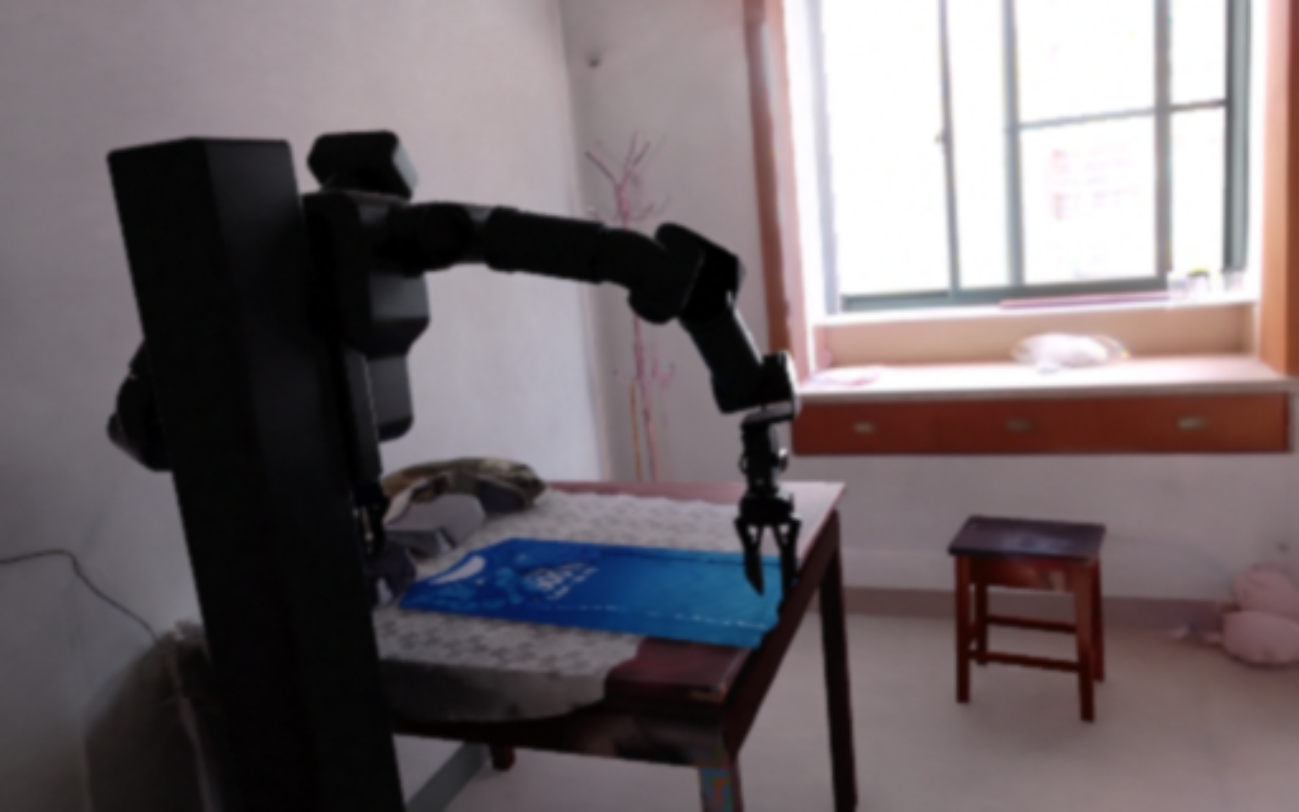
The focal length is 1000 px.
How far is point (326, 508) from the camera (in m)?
1.365
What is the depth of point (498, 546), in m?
2.078
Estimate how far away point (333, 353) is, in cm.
137.4
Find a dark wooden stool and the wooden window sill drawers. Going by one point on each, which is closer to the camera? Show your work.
Dark wooden stool: pixel (1061, 556), depth ≈ 262.8 cm
Wooden window sill drawers: pixel (907, 432), depth ≈ 329.6 cm
Compare the depths: 262.8 < 329.6
Answer: dark wooden stool
